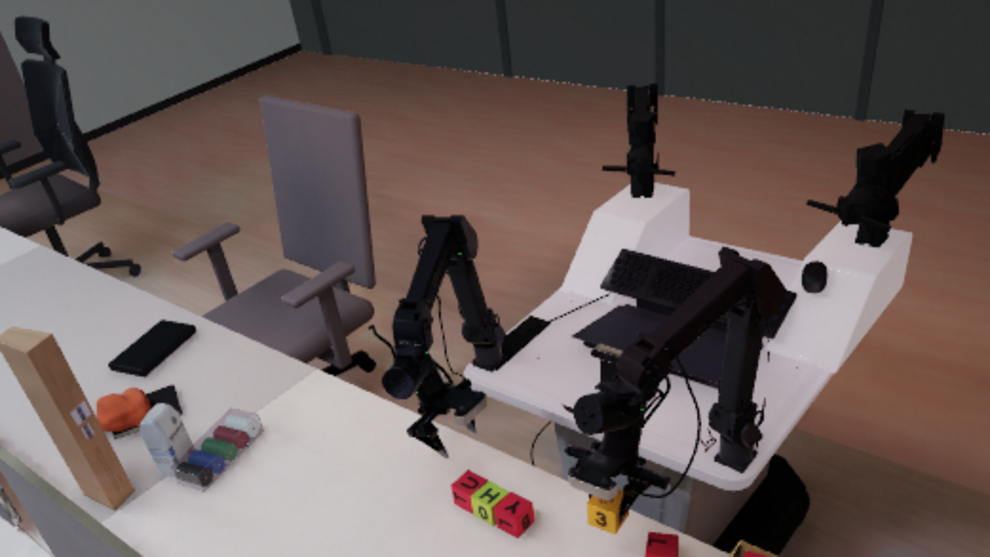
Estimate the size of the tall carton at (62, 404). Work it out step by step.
Actual span ≈ 41.2 cm
Edge pixels: (17, 327), (121, 505)
Span in the image = √((121 − 17)² + (505 − 327)²) = 206 px
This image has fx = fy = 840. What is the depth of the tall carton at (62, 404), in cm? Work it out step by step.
Distance from the camera = focal length × actual span / span in the image = 840 × 41.2 / 206 = 168.0 cm
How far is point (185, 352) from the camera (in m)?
2.159
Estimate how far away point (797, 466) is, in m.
2.567
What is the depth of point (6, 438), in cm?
197.2
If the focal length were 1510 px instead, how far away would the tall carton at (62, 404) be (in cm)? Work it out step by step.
Distance from the camera = focal length × actual span / span in the image = 1510 × 41.2 / 206 = 302.0 cm
